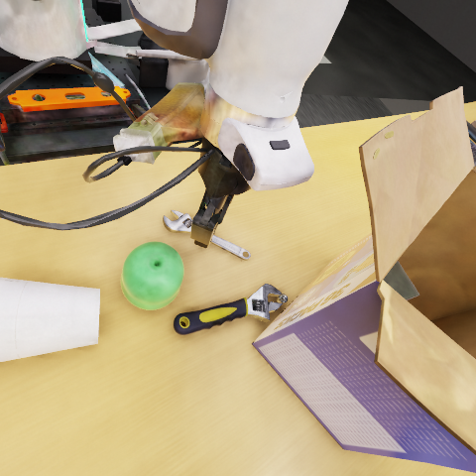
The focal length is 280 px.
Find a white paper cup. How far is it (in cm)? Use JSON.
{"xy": [9, 311], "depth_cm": 25.1}
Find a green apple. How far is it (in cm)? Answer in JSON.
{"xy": [153, 276], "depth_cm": 31.6}
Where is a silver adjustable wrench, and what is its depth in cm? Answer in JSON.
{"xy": [179, 227], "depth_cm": 42.8}
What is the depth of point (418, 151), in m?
0.218
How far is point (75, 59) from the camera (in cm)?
49.6
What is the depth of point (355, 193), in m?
0.619
